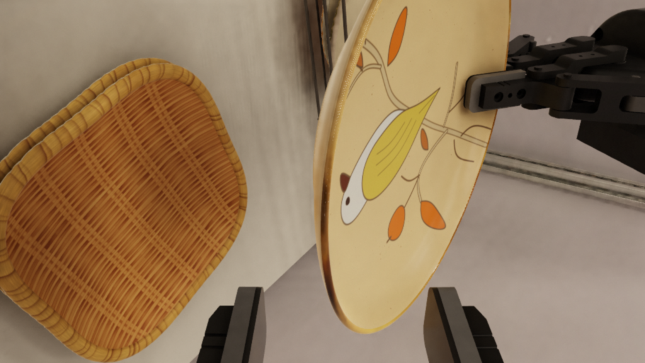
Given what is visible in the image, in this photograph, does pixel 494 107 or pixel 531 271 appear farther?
pixel 531 271

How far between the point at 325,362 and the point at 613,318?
13.71 inches

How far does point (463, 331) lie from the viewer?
0.129 meters

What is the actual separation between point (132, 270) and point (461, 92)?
0.939 feet

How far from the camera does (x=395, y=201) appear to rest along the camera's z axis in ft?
0.923

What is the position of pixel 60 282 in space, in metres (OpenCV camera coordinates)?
(-0.179, 0.069, 0.346)

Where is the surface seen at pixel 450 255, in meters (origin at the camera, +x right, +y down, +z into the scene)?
(0.179, 0.104, 0.710)

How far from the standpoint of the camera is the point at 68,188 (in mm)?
338

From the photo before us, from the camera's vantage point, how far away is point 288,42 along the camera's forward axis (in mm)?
546

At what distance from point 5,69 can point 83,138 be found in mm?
60

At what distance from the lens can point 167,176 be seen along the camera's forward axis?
0.416 metres

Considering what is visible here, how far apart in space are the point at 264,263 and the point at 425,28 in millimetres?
425

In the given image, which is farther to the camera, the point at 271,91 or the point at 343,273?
the point at 271,91

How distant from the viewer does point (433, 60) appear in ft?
0.883

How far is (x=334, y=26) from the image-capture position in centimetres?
50.8

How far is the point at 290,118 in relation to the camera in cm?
58.6

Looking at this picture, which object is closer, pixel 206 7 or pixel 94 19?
pixel 94 19
